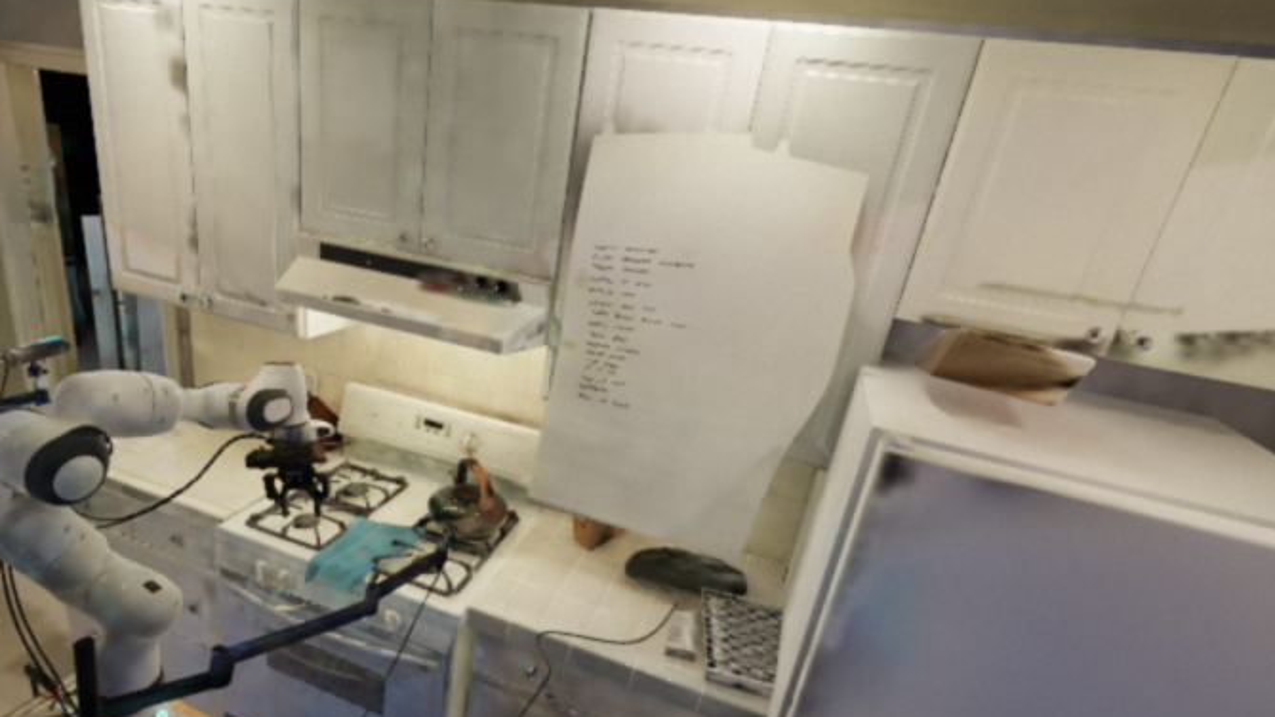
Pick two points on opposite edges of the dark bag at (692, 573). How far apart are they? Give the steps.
Actual size ~ 33.4 cm
Edge pixels: (625, 563), (747, 582)
Size in pixels = sqrt((747 - 625)**2 + (582 - 563)**2) = 123 px
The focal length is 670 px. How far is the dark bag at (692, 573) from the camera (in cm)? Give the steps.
Distance from the camera = focal length * actual size / size in pixels = 670 * 33.4 / 123 = 181.9 cm
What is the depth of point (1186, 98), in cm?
115.7
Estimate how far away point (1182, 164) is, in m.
1.185
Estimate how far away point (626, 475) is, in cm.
169.0
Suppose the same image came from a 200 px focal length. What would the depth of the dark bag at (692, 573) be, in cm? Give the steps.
Distance from the camera = focal length * actual size / size in pixels = 200 * 33.4 / 123 = 54.3 cm
